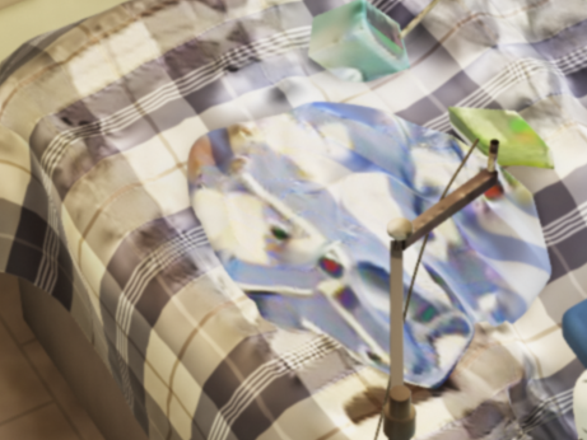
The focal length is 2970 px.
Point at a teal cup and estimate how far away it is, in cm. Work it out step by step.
Location: (352, 52)
Opposite edges: (374, 6), (376, 78)
Size in the image = sqrt((376 - 374)^2 + (78 - 6)^2) = 72 px
Physical size ≈ 12.6 cm
Distance = focal length * physical size / size in the image = 2970 * 12.6 / 72 = 519.8 cm
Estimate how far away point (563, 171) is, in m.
4.999
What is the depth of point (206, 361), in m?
4.862
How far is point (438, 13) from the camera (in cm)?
525.6
